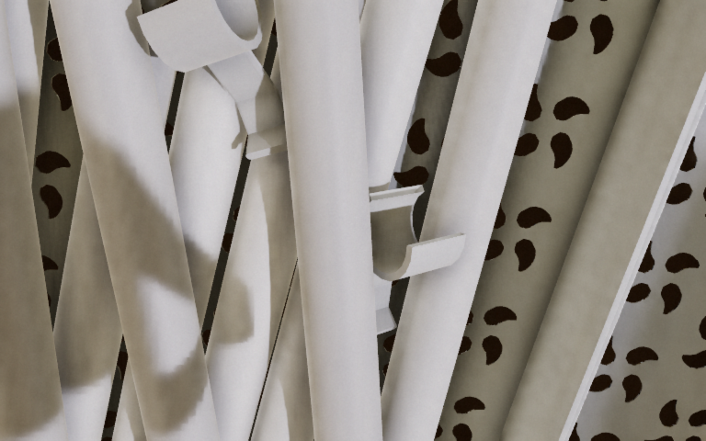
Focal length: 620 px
Okay, the white rod at pixel (345,227) versus the white tray at pixel (688,381): which one's closer to the camera?
the white rod
Of the small white hook at pixel (221,50) and pixel (525,296), which sits deeper in the scene?
pixel (525,296)
camera to pixel (392,383) distance pls
Use centimetres.
around 16.5 centimeters
Given pixel (693,429) and pixel (83,348), return the one closer to the camera.
pixel (83,348)
Estimate depth: pixel (245,294). Use centimetres.
around 15.3 centimeters
Compute the depth of pixel (89,327) in camera coordinates. Use centimetres.
around 15.5 centimeters
Any idea how far the white rod at pixel (345,227) is from the white tray at pixel (688,381), in centimetres?
around 11.9 centimeters
